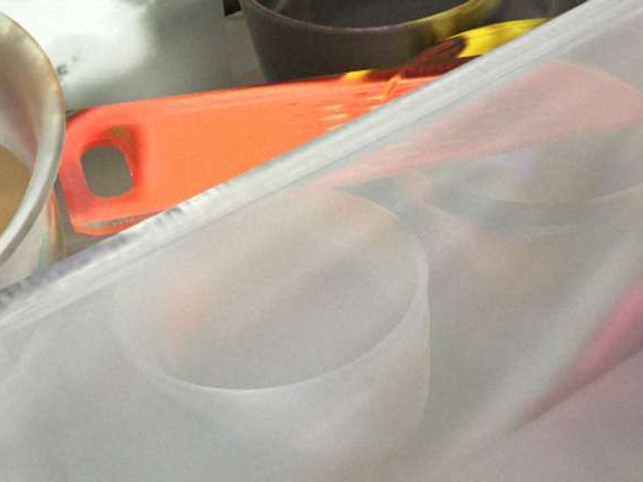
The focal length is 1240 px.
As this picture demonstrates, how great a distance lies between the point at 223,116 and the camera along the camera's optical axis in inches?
23.10

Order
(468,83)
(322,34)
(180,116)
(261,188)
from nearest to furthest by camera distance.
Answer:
(261,188) → (468,83) → (180,116) → (322,34)

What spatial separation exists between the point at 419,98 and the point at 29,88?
0.203 meters

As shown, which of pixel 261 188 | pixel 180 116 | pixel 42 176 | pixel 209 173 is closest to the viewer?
pixel 261 188

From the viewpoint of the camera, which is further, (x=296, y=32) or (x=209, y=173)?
(x=296, y=32)

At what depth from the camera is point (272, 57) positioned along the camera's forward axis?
67.2 cm

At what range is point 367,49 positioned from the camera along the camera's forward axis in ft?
2.073

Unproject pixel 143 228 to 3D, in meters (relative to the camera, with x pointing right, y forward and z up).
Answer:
(-0.057, 0.392, 0.004)

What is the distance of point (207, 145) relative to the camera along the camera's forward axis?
56.8 cm

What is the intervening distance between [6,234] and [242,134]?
142 millimetres

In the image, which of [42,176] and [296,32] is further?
[296,32]

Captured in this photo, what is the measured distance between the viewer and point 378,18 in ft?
2.583

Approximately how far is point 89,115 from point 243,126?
2.95 inches

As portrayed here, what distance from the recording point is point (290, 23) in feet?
2.072

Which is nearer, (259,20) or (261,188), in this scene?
(261,188)

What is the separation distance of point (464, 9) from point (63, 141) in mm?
229

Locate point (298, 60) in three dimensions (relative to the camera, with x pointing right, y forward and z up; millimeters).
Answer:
(-12, 654, 95)

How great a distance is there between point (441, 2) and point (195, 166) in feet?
0.974

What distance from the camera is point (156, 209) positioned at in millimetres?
532

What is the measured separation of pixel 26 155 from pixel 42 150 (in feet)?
0.360

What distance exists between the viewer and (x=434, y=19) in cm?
62.1

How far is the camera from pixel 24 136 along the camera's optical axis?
0.597 meters

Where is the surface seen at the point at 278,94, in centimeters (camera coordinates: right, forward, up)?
(-2.1, 59.9, 7.1)
